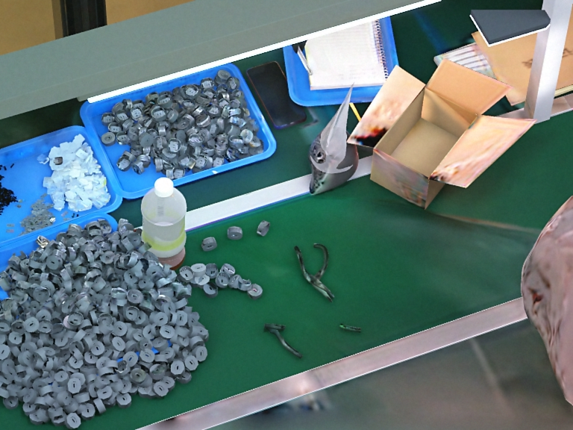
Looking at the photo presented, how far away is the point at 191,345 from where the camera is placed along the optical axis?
398.2 cm

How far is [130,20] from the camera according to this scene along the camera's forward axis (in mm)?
3071

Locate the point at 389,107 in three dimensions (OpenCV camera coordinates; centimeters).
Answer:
(19.7, -20.6, 421.5)

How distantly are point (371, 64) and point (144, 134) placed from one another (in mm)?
497

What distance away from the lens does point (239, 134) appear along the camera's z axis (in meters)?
4.27

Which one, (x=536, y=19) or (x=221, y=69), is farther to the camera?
(x=221, y=69)

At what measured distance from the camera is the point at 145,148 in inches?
167.58

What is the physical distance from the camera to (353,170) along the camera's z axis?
4220 millimetres

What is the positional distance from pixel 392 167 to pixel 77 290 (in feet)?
2.13

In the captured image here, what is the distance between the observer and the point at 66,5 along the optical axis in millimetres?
4750

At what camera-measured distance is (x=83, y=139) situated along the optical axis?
14.026 ft

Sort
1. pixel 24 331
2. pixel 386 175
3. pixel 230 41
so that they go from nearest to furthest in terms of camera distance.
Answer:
pixel 230 41
pixel 24 331
pixel 386 175

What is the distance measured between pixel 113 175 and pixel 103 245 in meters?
0.20

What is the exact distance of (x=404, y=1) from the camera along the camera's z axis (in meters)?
3.15

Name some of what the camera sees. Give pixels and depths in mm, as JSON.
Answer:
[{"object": "cardboard box", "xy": [439, 122], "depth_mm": 4316}, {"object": "black phone", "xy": [268, 87], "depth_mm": 4376}]

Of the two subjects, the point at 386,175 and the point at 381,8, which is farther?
the point at 386,175

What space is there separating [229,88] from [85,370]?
2.380 ft

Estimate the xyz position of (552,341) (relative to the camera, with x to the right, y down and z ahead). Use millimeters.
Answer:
(485, 230, 3996)
